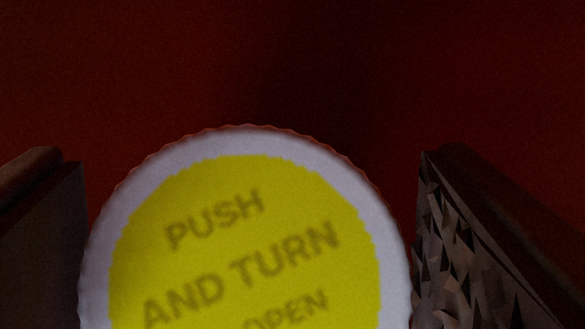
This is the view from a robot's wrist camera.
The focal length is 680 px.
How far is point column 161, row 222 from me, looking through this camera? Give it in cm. 7.5 centimetres.
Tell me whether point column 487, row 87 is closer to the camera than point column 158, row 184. No.
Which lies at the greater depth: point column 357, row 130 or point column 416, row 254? Point column 357, row 130.
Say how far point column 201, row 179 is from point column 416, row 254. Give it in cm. 2.8 centimetres.
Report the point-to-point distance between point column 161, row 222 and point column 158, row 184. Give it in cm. 0.4 centimetres.
